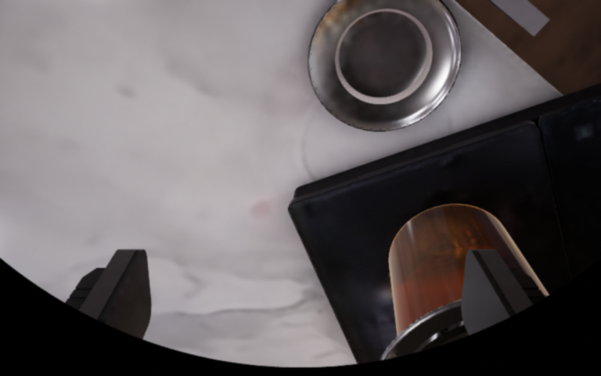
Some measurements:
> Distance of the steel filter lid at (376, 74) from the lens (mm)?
307
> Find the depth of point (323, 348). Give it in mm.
392
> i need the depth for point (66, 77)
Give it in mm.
310
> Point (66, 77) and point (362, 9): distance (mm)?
148
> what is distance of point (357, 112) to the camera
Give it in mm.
311
